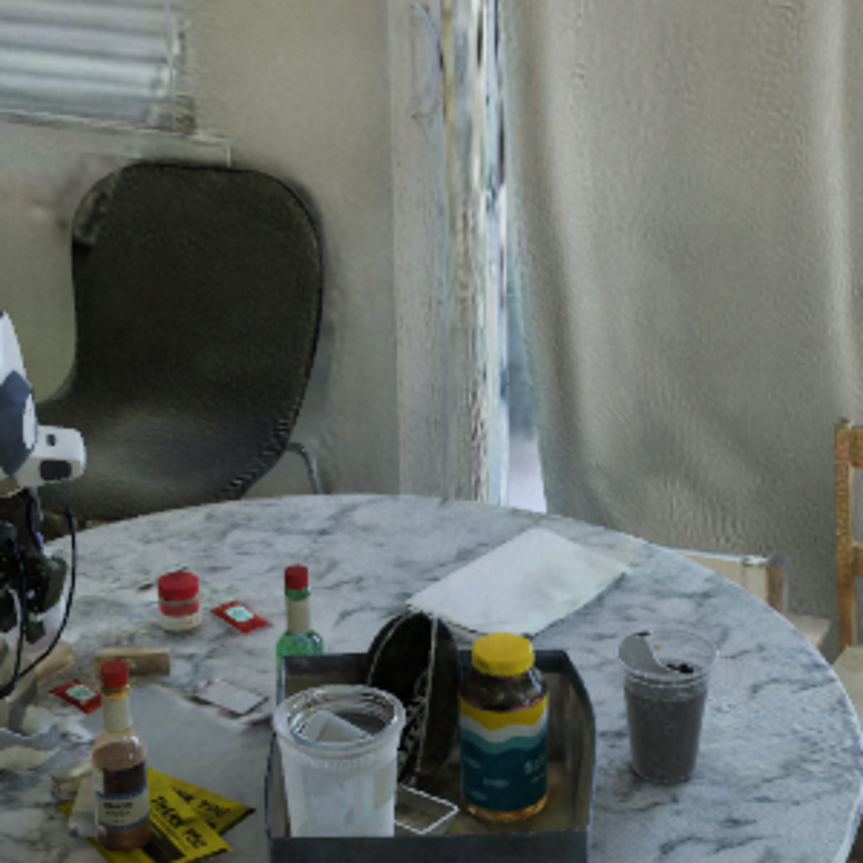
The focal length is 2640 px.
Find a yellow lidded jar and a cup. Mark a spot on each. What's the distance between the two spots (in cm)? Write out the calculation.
Yellow lidded jar: at (499, 714), depth: about 236.5 cm
Cup: at (674, 697), depth: about 242.0 cm
Gap across the image: about 16.3 cm
Depth gap = 242.0 - 236.5 = 5.5 cm
Total distance = sqrt(gap across the image^2 + depth gap^2) = sqrt(16.3^2 + 5.5^2) = 17.2 cm
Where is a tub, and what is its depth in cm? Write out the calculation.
Pixel: (349, 801)
Opposite edges: (282, 760), (396, 760)
Size in the image = 396 - 282 = 114 px
True size: about 10.0 cm
Distance = focal length * true size / size in the image = 2640 * 10.0 / 114 = 231.6 cm
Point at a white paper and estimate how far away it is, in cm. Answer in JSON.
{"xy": [545, 565], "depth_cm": 286.3}
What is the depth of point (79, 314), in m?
4.134
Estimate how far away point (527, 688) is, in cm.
237.3
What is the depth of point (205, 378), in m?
4.072
